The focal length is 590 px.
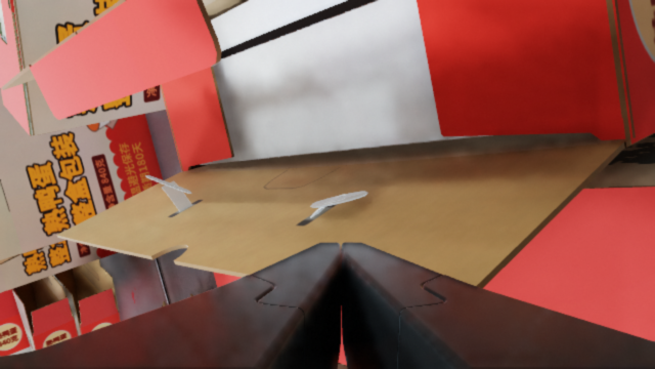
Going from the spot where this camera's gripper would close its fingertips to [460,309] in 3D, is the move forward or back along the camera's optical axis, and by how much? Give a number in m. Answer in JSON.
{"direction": "back", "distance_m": 0.056}

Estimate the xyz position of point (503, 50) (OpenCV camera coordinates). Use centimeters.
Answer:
(5.5, -4.2, 18.5)

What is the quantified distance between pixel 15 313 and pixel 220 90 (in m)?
1.09

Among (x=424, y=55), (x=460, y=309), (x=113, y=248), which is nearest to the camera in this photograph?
(x=460, y=309)

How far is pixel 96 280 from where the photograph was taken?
1.35 metres

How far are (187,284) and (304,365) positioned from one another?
0.95 meters

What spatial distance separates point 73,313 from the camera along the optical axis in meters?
1.25

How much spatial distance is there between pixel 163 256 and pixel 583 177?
0.95 m

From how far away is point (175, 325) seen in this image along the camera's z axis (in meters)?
0.05

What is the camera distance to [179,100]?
355 mm

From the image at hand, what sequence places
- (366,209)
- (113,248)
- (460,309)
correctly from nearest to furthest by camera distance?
(460,309) → (366,209) → (113,248)

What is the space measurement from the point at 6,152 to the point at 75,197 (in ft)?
0.35

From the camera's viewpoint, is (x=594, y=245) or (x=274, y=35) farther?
(x=274, y=35)

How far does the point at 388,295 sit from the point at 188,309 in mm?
22

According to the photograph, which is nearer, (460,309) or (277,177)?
(460,309)

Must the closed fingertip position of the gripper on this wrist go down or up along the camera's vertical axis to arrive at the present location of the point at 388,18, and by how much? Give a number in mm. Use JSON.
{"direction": "up", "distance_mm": 78}

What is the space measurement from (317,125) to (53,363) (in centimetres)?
23.8

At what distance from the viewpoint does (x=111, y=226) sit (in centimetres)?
30.4

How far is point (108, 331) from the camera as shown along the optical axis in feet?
0.17

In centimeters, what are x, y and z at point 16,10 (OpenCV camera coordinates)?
(-28.6, -16.0, 54.6)

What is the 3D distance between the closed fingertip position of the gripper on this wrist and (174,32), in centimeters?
8.5

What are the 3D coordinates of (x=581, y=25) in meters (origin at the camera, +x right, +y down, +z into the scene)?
(0.070, -0.044, 0.164)

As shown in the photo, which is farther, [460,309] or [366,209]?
[366,209]

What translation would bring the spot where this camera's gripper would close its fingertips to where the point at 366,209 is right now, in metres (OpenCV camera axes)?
(0.010, -0.007, 0.073)

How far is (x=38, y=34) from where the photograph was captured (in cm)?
56.9

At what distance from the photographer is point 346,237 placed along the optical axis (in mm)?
173

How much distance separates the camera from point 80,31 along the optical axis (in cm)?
21.2
